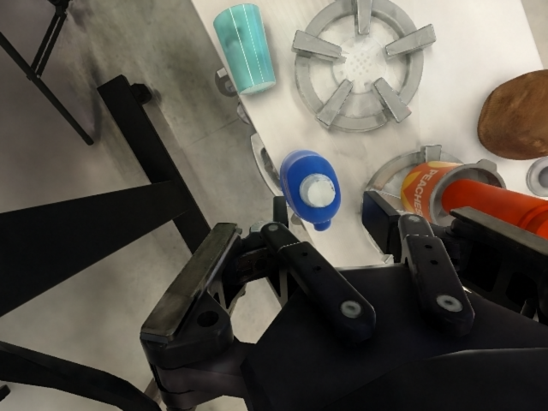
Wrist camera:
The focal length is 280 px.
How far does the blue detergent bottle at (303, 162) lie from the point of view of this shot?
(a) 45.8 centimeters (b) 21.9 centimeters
b
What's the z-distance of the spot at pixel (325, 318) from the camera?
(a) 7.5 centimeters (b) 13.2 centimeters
a
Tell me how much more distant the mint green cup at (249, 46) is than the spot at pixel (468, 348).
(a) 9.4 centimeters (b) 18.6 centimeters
b
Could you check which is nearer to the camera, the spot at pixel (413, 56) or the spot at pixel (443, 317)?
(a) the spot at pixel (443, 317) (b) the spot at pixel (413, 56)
a
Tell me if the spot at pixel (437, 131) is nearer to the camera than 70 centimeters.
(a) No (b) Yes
b
